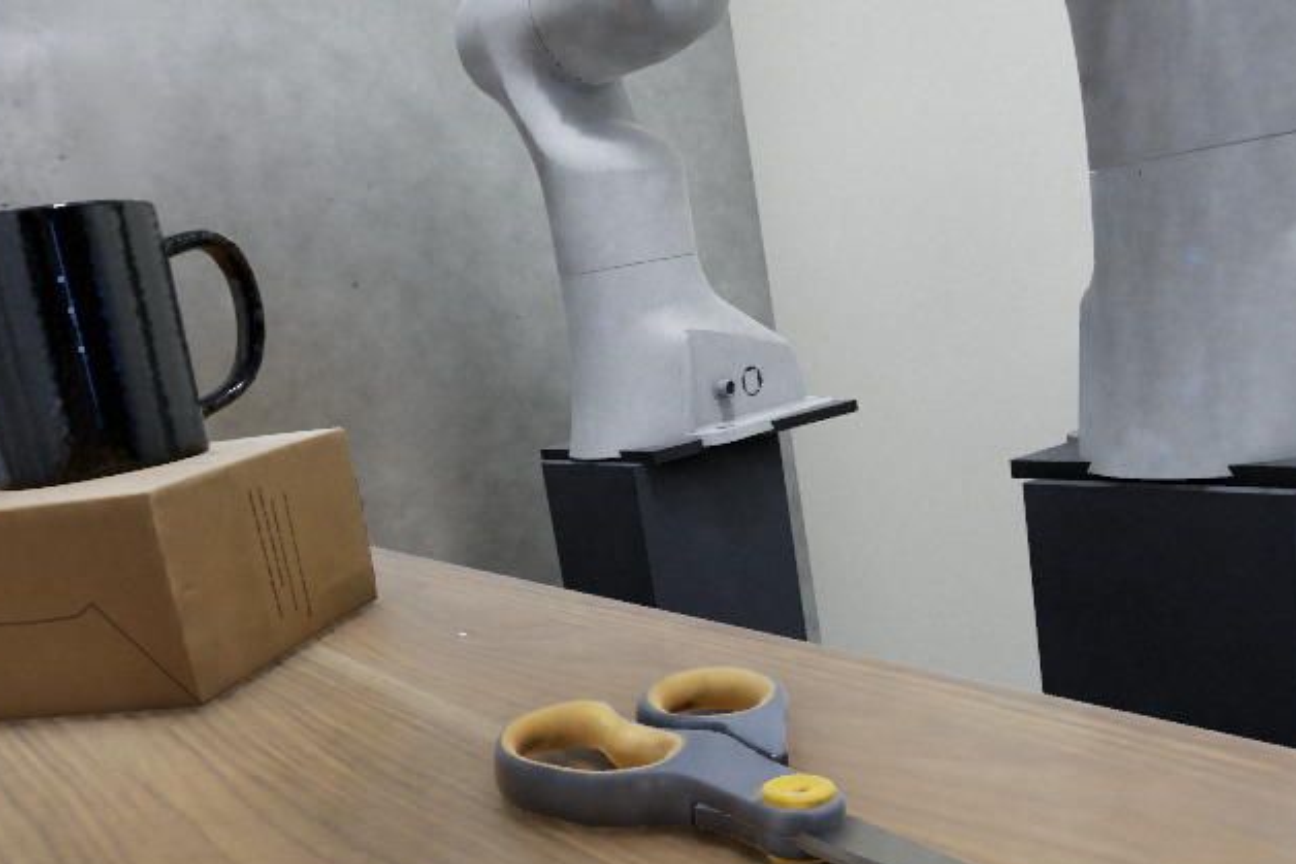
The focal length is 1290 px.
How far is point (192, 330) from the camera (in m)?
1.333
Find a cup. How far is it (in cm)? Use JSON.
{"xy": [60, 392], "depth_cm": 51.3}
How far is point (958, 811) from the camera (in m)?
0.294
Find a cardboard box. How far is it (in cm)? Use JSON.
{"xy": [112, 603], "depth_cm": 48.8}
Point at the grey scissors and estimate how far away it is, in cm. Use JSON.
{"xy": [698, 768], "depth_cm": 30.7}
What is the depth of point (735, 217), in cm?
165.9
